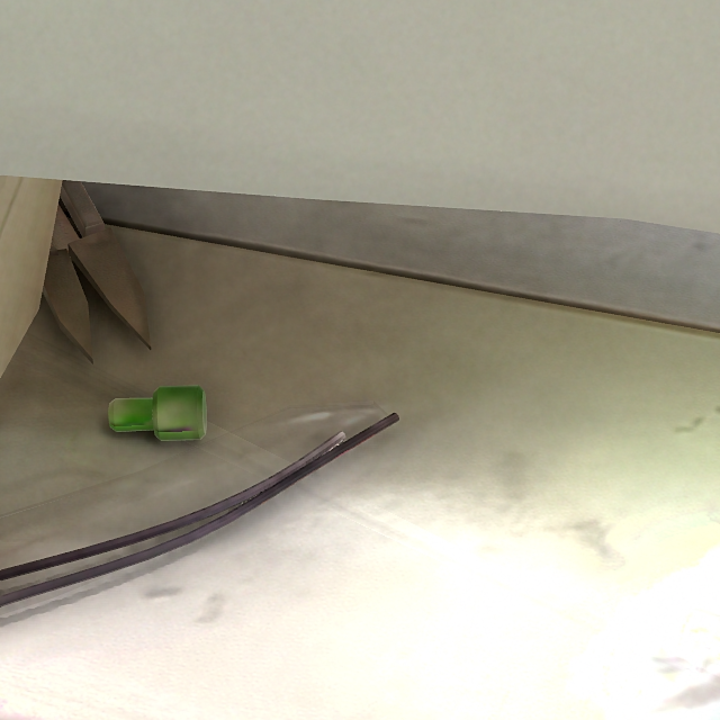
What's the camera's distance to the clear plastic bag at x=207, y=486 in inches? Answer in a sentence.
Relative to the camera, the clear plastic bag at x=207, y=486 sits at a depth of 23.9 inches.
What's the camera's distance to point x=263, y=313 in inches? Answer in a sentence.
Relative to the camera, point x=263, y=313 sits at a depth of 26.0 inches.
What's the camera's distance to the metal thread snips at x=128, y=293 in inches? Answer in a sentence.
Relative to the camera, the metal thread snips at x=128, y=293 sit at a depth of 25.9 inches.
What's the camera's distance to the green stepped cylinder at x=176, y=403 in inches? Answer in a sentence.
Relative to the camera, the green stepped cylinder at x=176, y=403 sits at a depth of 24.1 inches.
